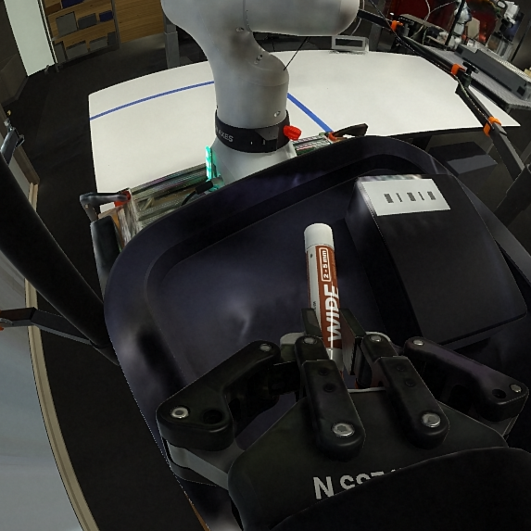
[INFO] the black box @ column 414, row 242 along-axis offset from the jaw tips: 5.7 cm
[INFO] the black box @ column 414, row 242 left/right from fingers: 7.9 cm right
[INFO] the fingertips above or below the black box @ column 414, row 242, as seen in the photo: below
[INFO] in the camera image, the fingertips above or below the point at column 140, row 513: above
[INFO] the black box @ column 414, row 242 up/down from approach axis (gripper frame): 3.9 cm up
